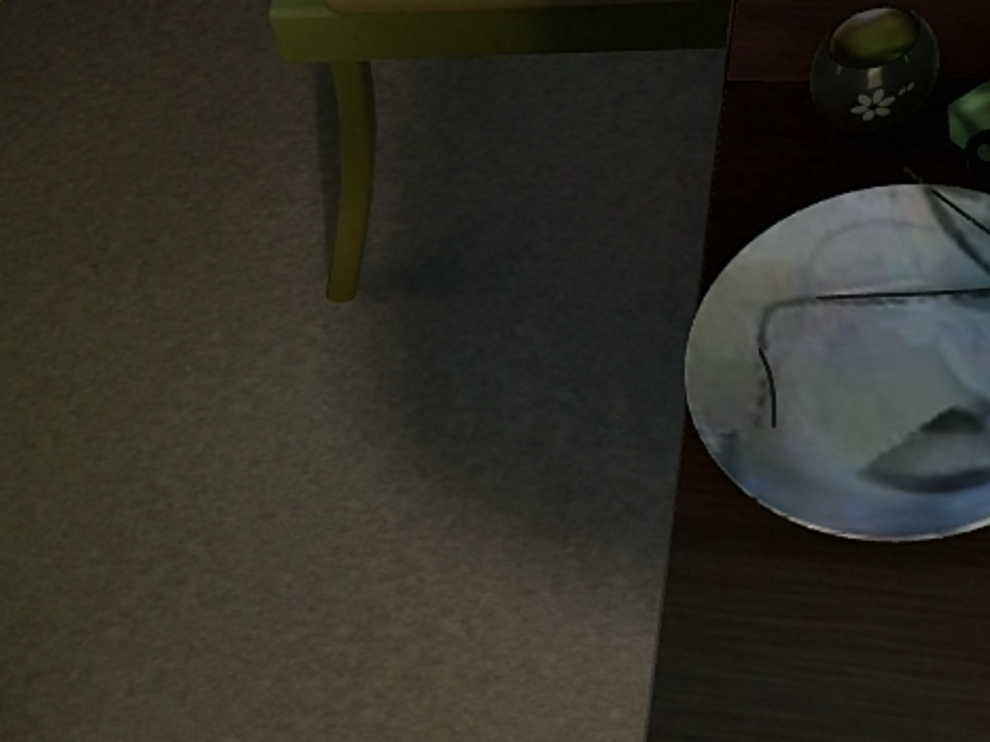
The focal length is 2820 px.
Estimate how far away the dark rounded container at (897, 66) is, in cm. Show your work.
Real size ~ 6.8 cm
Edges: (811, 67), (938, 67)
Size in the image = 938 - 811 = 127 px
Depth = focal length * real size / size in the image = 2820 * 6.8 / 127 = 151.0 cm
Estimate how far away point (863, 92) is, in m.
1.535
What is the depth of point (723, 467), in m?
1.438
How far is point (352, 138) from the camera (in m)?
2.385
